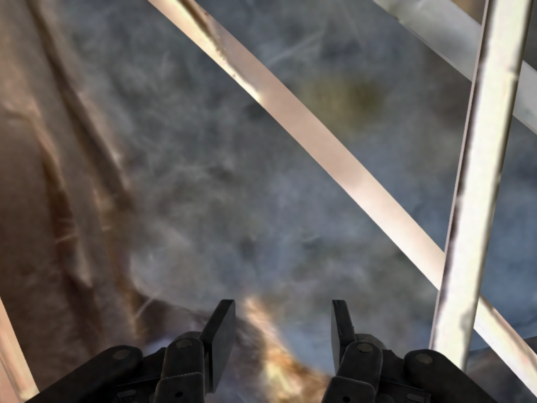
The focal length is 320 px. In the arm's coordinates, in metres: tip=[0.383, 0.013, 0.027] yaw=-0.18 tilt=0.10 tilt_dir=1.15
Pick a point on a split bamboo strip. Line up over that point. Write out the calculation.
Split bamboo strip: at (502, 82)
Spot straight below the gripper: (290, 261)
Error right in the image ~ 0.146 m
Error up in the image ~ 0.137 m
Image right, in the arm's axes = (cos(yaw), sin(yaw)) = (cos(-0.18), sin(-0.18)) = (0.984, -0.179)
Image up, in the arm's axes = (-sin(yaw), cos(yaw)) = (0.179, 0.984)
Move = error right * image right + error up * image up = 0.146 * (0.984, -0.179) + 0.137 * (0.179, 0.984) = (0.168, 0.109) m
Goal = tip + move = (0.383, 0.013) + (0.168, 0.109) = (0.551, 0.122) m
Length of the move = sqrt(0.168**2 + 0.109**2) = 0.200 m
Lined up to begin with (within 0.02 m)? 0.200 >= 0.02, so no
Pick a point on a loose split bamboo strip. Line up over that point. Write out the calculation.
Loose split bamboo strip: at (386, 211)
Spot straight below the gripper: (290, 261)
Error right in the image ~ 0.072 m
Error up in the image ~ 0.047 m
Image right, in the arm's axes = (cos(yaw), sin(yaw)) = (cos(-0.18), sin(-0.18)) = (0.984, -0.179)
Image up, in the arm's axes = (-sin(yaw), cos(yaw)) = (0.179, 0.984)
Move = error right * image right + error up * image up = 0.072 * (0.984, -0.179) + 0.047 * (0.179, 0.984) = (0.079, 0.033) m
Goal = tip + move = (0.383, 0.013) + (0.079, 0.033) = (0.462, 0.046) m
Length of the move = sqrt(0.079**2 + 0.033**2) = 0.086 m
Lined up to begin with (within 0.02 m)? 0.086 >= 0.02, so no
